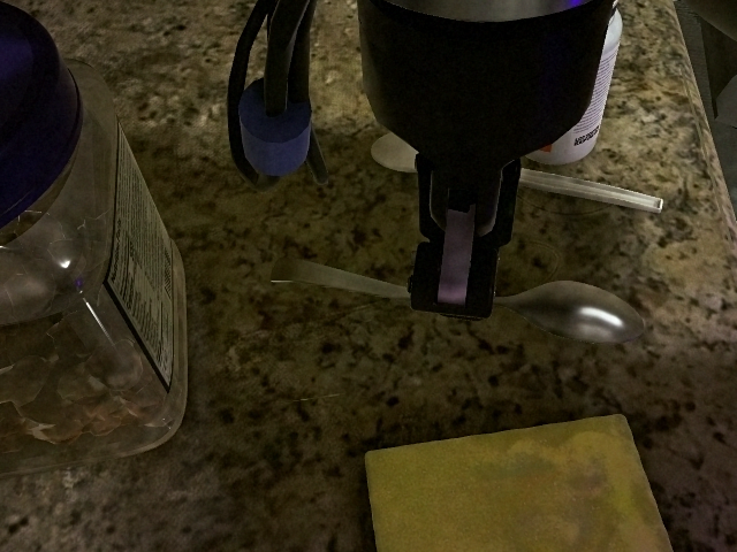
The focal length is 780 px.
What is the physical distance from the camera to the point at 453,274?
0.833 ft

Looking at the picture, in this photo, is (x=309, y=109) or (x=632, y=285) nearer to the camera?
(x=309, y=109)

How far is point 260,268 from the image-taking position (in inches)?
16.53

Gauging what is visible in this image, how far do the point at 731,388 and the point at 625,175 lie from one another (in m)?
0.139

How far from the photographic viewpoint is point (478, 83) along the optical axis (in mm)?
210

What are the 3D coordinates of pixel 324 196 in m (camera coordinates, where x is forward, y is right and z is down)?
(0.448, -0.026, -0.046)

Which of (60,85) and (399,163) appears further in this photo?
(399,163)

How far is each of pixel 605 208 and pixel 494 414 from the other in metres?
0.142

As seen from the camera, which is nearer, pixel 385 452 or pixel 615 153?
pixel 385 452

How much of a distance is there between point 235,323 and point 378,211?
0.104 metres

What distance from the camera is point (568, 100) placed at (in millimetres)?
225

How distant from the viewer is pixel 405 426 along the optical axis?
360 mm

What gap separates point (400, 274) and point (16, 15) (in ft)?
0.712

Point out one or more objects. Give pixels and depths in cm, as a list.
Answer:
- white spoon (569, 188): 43.6 cm
- silver metal spoon (598, 326): 33.6 cm

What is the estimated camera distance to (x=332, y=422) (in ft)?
1.192

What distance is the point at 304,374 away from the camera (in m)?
0.380

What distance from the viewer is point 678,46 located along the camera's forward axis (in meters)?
0.507

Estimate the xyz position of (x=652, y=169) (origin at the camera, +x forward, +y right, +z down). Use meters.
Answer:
(0.443, 0.162, -0.061)
